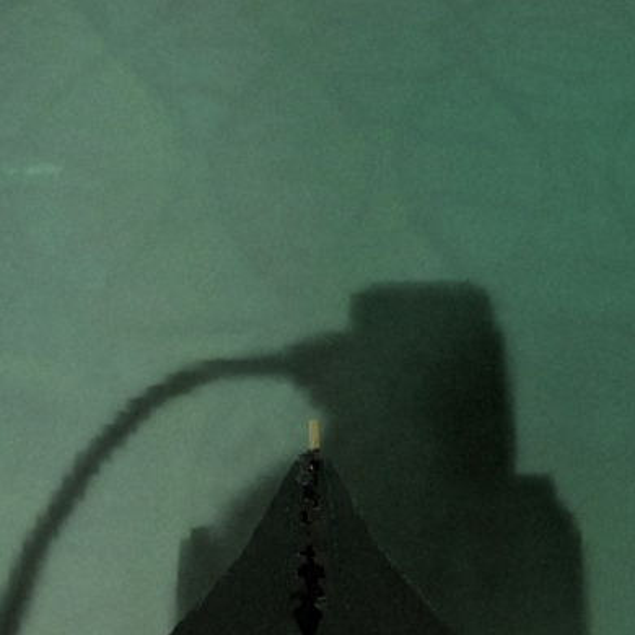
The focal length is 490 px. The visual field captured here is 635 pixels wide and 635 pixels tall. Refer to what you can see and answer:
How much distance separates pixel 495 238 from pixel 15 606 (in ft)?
0.562

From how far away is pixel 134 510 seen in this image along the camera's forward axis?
131 millimetres

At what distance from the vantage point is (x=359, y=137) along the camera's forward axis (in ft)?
0.573

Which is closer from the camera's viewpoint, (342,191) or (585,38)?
(342,191)

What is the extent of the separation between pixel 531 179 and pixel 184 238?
0.122 m

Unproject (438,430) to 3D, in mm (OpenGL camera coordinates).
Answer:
(36, -33, -142)

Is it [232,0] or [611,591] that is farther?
[232,0]

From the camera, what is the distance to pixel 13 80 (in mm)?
174

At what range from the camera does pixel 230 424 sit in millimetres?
140

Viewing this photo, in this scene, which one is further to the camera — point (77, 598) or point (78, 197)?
point (78, 197)

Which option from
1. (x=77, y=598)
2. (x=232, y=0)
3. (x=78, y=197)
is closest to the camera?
(x=77, y=598)

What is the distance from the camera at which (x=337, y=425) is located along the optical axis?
14.1 centimetres

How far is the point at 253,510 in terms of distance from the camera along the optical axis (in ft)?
0.434

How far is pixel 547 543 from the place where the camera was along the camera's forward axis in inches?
5.23

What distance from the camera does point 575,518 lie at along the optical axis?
135mm

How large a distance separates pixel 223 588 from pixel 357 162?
0.477ft

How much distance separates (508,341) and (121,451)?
119 millimetres

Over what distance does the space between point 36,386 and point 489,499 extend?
0.131 m

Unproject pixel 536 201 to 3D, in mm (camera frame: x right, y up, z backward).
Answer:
(78, 41, -170)

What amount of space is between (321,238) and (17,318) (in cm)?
9.3

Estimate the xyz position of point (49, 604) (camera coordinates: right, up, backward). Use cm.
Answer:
(-6.6, -7.1, -12.3)

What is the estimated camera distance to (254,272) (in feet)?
0.509

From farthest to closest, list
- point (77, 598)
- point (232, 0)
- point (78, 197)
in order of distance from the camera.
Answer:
point (232, 0), point (78, 197), point (77, 598)
